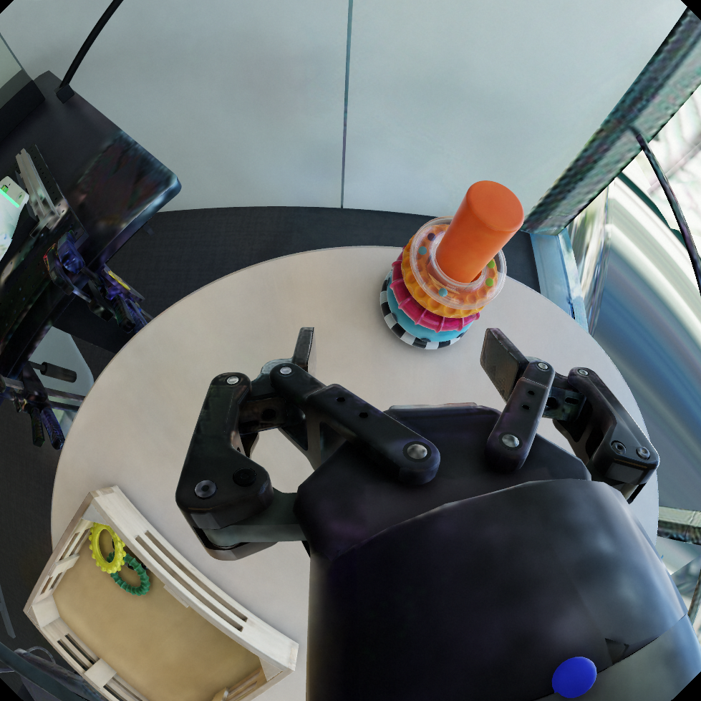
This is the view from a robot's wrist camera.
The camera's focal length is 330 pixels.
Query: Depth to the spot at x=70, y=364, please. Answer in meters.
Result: Somewhere near 0.913m.
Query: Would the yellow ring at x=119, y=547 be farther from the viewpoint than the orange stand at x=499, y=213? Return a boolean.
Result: True
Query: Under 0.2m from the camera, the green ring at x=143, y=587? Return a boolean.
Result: False
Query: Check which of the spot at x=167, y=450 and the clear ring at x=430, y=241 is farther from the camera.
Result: That's the spot at x=167, y=450.
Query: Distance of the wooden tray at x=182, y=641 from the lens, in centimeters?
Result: It's 25.7cm away.
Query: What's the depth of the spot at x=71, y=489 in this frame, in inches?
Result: About 11.5in.
